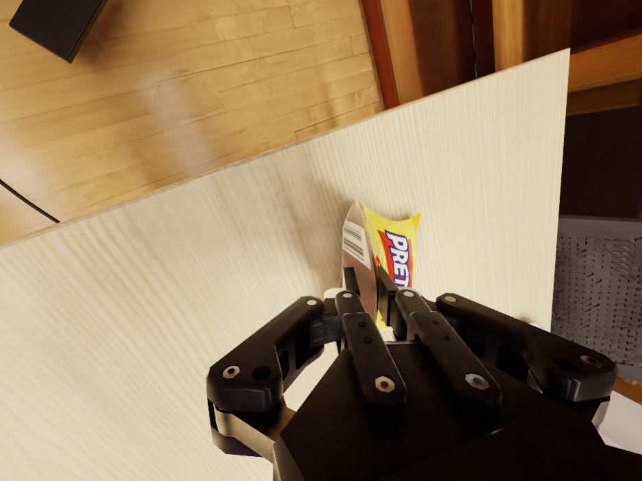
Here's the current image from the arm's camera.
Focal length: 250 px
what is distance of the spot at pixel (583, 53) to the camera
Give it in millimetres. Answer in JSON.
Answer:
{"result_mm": 450}
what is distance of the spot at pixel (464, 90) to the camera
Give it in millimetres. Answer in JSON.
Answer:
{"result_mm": 233}
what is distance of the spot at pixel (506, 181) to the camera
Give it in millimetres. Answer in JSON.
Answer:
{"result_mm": 302}
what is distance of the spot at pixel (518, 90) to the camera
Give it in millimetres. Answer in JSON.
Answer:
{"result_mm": 272}
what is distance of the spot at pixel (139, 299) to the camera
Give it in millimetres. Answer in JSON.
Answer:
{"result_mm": 148}
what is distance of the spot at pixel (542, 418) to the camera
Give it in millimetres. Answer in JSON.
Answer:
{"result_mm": 66}
